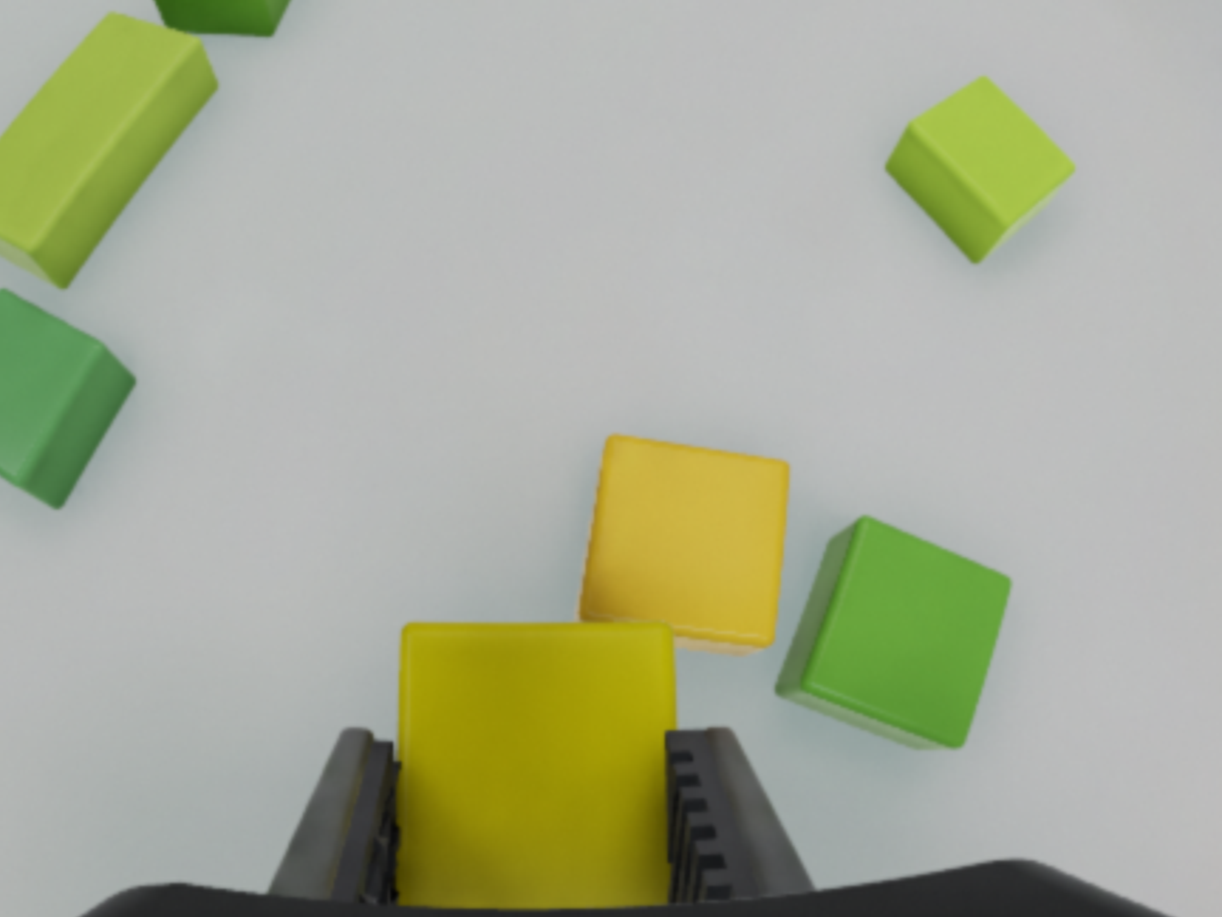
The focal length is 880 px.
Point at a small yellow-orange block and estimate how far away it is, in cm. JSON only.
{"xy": [668, 564], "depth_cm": 12.3}
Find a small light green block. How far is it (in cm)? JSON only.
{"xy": [991, 193], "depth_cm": 15.0}
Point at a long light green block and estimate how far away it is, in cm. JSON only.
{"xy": [49, 191], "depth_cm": 15.1}
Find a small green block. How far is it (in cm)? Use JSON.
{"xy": [52, 420], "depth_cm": 13.1}
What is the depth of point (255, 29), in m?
0.184
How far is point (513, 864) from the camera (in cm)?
7.7
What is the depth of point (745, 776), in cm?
7.5
